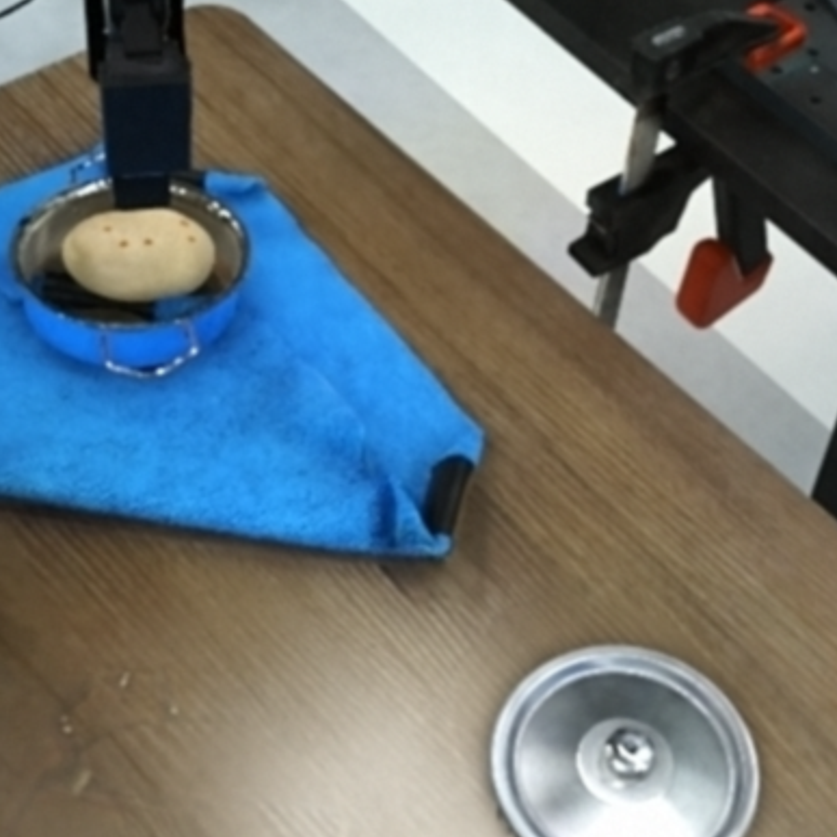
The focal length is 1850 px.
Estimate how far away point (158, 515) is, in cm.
71.7
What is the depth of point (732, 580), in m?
0.745
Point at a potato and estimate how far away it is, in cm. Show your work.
Pixel: (117, 269)
Edge pixels: (63, 255), (214, 255)
Span in the image = 214 - 63 = 151 px
True span ≈ 6.2 cm
Depth = focal length * true span / span in the image = 1850 * 6.2 / 151 = 76.0 cm
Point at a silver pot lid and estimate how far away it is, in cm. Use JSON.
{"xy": [574, 788], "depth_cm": 66.5}
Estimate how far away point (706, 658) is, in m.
0.717
